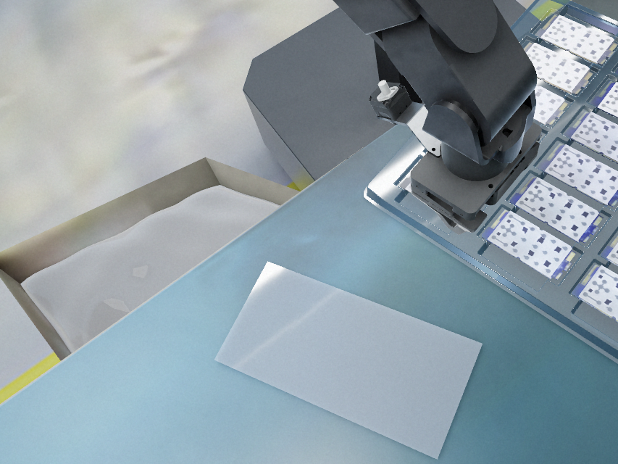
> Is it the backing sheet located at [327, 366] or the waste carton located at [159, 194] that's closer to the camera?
The backing sheet
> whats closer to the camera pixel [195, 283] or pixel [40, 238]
Pixel [195, 283]
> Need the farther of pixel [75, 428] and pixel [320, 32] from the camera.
Pixel [320, 32]
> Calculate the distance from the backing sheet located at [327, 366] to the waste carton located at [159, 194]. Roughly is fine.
62cm
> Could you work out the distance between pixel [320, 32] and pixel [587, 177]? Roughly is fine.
95cm
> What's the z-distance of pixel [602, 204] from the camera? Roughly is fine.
76cm
